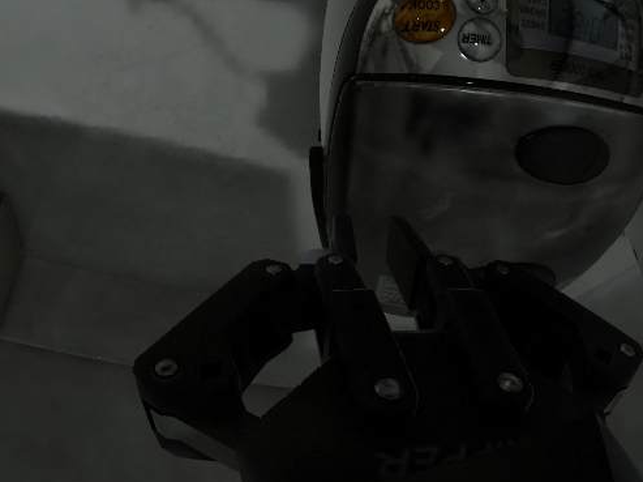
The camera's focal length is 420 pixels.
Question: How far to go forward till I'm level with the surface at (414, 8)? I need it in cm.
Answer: roughly 2.6 centimeters

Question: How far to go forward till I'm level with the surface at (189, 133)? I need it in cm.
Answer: roughly 28.1 centimeters

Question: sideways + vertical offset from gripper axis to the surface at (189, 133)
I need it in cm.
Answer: 14.1 centimeters left and 1.6 centimeters down

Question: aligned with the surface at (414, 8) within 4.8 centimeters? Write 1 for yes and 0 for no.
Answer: 0

